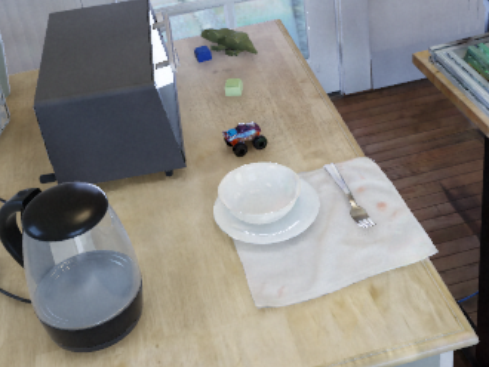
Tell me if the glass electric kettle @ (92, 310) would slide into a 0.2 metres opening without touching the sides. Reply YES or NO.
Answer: YES
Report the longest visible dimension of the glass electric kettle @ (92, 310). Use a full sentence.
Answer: The estimated length of the glass electric kettle @ (92, 310) is 0.23 metres.
